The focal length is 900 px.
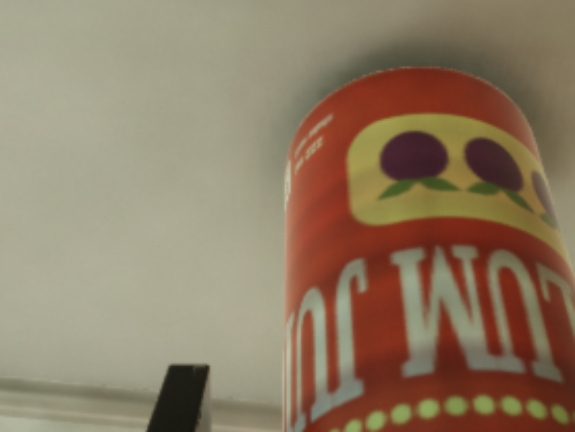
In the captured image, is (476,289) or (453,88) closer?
(476,289)

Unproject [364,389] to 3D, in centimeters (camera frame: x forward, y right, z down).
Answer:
(13.3, 1.1, 2.6)

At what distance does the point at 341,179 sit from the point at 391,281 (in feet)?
0.097

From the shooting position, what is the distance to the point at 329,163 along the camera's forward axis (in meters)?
0.173

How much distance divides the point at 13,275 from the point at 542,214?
141mm

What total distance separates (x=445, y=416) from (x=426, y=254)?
3.1 centimetres

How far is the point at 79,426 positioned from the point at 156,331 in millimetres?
55

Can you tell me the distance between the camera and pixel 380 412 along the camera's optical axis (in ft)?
0.423

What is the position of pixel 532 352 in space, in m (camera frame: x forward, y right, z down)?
(0.134, 0.037, 0.021)

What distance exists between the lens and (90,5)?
18.0 cm

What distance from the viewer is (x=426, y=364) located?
0.131 m

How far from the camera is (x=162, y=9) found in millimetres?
181

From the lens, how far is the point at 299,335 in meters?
0.154

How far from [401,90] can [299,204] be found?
0.100 feet

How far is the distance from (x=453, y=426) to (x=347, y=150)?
2.56 inches

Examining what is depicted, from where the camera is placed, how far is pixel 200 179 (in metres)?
0.213

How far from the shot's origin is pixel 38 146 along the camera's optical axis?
0.678ft

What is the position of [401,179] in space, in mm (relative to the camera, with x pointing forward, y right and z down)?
(160, 21, -7)

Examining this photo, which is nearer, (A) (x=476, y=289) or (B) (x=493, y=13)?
(A) (x=476, y=289)

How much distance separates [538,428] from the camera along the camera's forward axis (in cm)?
12.4
